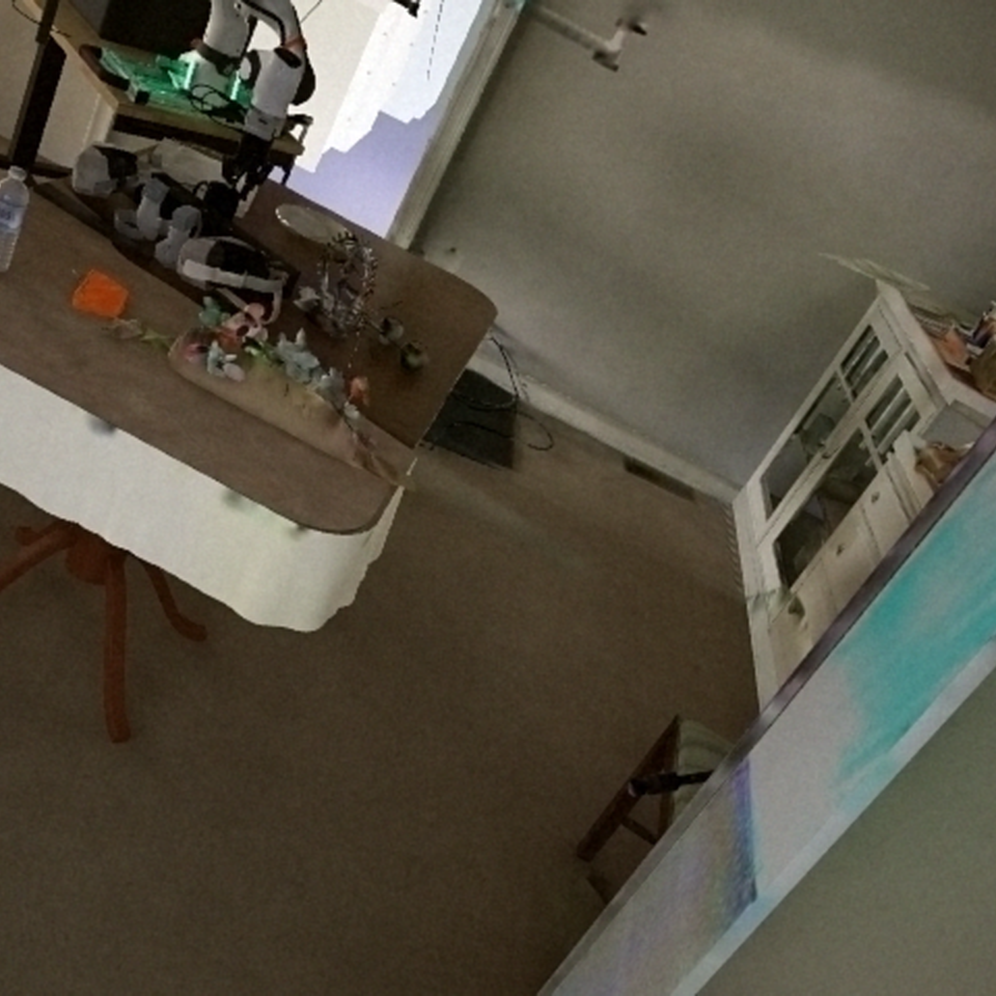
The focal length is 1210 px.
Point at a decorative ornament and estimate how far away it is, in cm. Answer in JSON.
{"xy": [318, 314], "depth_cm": 265.0}
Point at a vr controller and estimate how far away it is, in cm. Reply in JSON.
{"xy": [146, 225], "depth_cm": 262.6}
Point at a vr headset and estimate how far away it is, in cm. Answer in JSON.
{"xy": [196, 266], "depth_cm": 249.8}
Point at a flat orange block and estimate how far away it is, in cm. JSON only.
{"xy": [88, 299], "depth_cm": 228.3}
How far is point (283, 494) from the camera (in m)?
2.02
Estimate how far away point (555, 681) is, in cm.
339.8
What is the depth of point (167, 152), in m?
3.16
